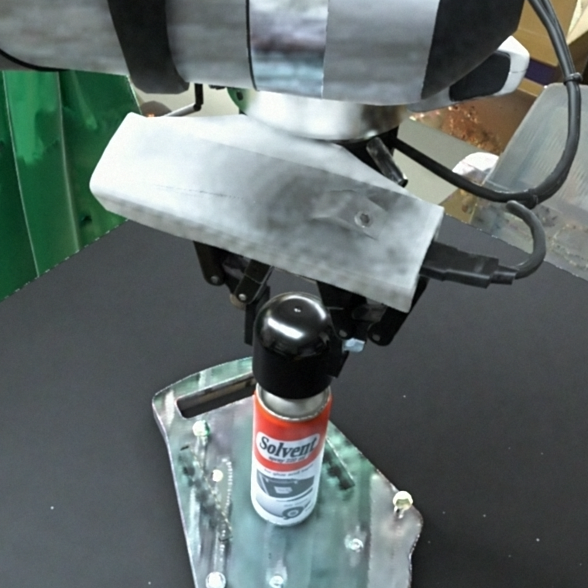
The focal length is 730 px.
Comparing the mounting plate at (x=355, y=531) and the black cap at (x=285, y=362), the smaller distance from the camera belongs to the black cap.
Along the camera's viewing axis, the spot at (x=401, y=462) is 25.5 inches out.
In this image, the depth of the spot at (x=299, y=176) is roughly 10.9 inches.
